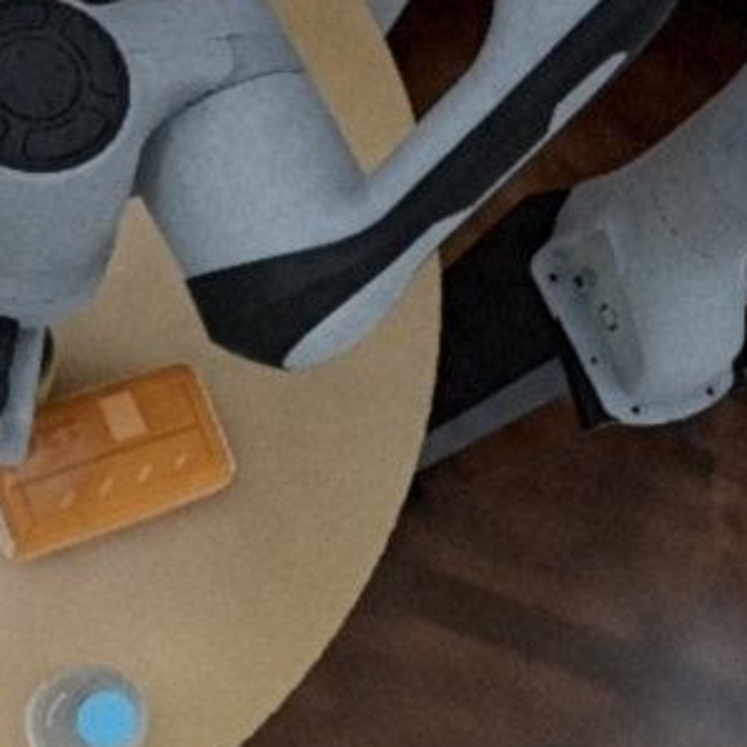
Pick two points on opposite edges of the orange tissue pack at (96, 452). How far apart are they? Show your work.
True size ≈ 9.7 cm
Edge pixels: (75, 393), (123, 526)
Apparent size = √((123 − 75)² + (526 − 393)²) = 141 px
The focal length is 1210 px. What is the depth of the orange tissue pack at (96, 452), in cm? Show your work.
Distance from the camera = focal length × true size / apparent size = 1210 × 9.7 / 141 = 83.2 cm
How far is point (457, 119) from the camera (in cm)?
48.4
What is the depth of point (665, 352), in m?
0.988
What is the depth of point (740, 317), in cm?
101.4
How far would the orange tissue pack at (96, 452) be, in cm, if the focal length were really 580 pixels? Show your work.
Distance from the camera = focal length × true size / apparent size = 580 × 9.7 / 141 = 39.9 cm
